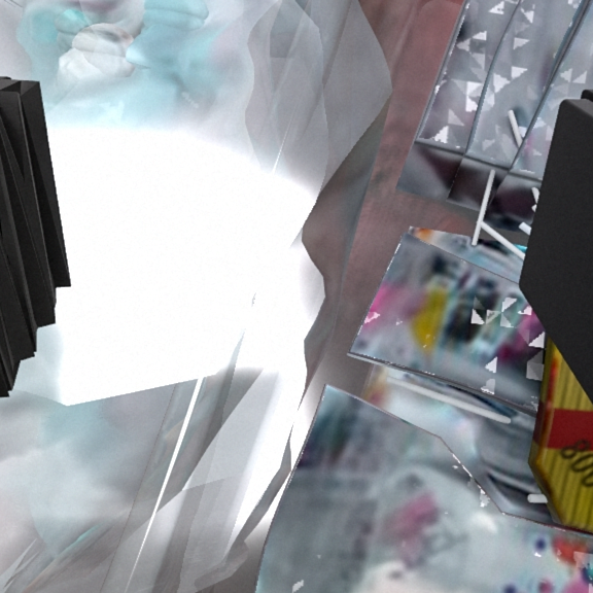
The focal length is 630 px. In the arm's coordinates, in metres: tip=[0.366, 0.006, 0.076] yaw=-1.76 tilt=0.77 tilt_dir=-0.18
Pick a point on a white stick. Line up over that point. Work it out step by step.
White stick: at (497, 416)
Going straight down, the gripper lands at: (292, 352)
Offset right in the image: about 0.095 m
Offset up in the image: about -0.021 m
Image right, in the arm's axes = (cos(yaw), sin(yaw)) = (cos(-1.76), sin(-1.76)) = (-0.188, -0.982)
Image up, in the arm's axes = (-sin(yaw), cos(yaw)) = (0.982, -0.188)
Move = offset right * image right + offset up * image up = 0.095 * (-0.188, -0.982) + (-0.021) * (0.982, -0.188) = (-0.038, -0.089) m
Goal = tip + move = (0.366, 0.006) + (-0.038, -0.089) = (0.328, -0.083) m
Distance to move = sqrt((-0.038)^2 + (-0.089)^2) = 0.097 m
Lined up before moving (within 0.02 m)? 0.097 >= 0.02, so no
